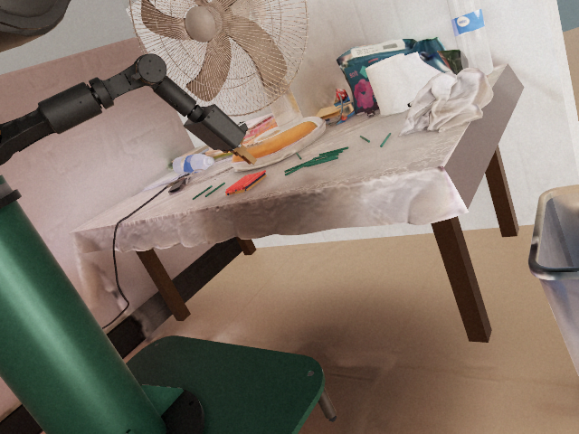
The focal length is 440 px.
range to the grey towel at (x=459, y=98) - 823 mm
sensor-to-surface at (x=289, y=393) distance - 664 mm
the dark green packet at (x=452, y=54)/the surface at (x=37, y=259) closer to camera - the surface at (x=37, y=259)
distance the table fan at (x=218, y=31) to the dark green packet at (x=452, y=54) - 571 mm
